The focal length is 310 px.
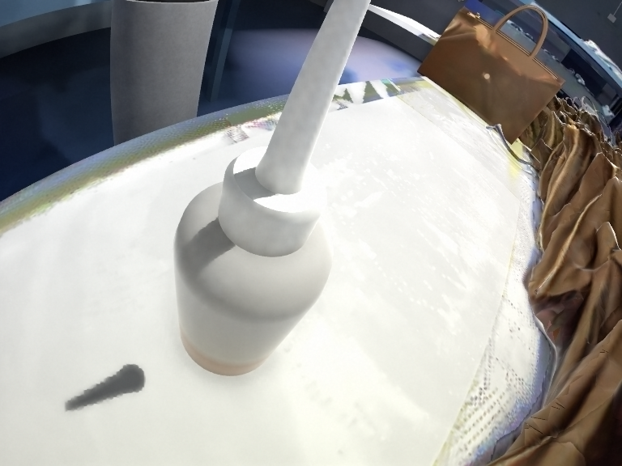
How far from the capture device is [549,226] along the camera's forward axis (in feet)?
1.242

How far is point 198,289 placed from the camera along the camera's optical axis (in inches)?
3.29

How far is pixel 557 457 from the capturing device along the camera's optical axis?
0.108m

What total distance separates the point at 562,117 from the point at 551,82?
171 millimetres

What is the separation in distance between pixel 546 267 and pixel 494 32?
0.726 metres

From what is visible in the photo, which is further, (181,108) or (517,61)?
(517,61)

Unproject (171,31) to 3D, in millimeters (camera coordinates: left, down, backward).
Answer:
(203, -294, -348)

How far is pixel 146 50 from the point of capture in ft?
1.167

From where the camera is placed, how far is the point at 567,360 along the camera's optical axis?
0.676ft

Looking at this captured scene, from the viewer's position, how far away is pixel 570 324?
239 mm

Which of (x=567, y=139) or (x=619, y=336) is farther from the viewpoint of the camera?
(x=567, y=139)

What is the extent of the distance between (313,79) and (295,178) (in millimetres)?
25

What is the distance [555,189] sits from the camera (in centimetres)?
40.1

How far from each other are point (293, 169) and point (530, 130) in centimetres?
91.6

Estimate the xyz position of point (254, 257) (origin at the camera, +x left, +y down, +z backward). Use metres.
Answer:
(0.015, 0.007, -0.083)

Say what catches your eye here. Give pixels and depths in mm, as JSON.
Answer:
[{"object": "squeeze bottle", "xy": [248, 311], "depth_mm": 83}, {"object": "brown bag", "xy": [497, 75], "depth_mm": 651}]

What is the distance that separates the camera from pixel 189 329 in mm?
113

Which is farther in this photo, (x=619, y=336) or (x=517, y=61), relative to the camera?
(x=517, y=61)
